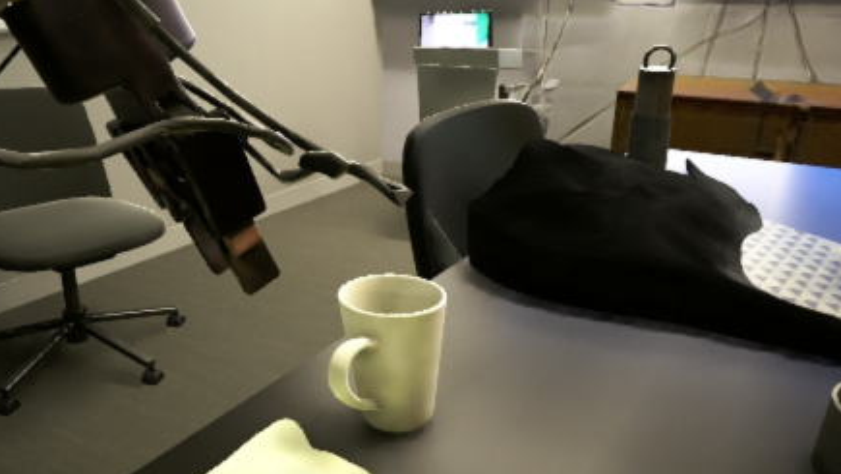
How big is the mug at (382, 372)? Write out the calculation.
Real size ≈ 12.5 cm
Endpoints: (376, 427), (394, 274)
Size in pixels = √((394 − 376)² + (427 − 274)²) = 154 px
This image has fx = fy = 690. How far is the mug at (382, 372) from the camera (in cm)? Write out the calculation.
Depth = focal length × real size / size in pixels = 690 × 12.5 / 154 = 56.0 cm
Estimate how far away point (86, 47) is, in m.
0.307
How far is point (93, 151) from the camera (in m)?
0.216
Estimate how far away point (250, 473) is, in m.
0.480
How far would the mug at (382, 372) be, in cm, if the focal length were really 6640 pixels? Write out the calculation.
Depth = focal length × real size / size in pixels = 6640 × 12.5 / 154 = 539.0 cm
